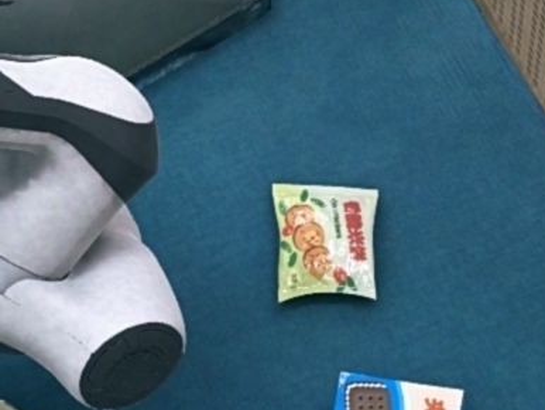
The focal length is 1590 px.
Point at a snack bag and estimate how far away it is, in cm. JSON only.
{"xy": [318, 265], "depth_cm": 131.9}
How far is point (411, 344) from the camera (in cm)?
131.0
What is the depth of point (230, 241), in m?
1.365
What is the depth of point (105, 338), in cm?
93.2
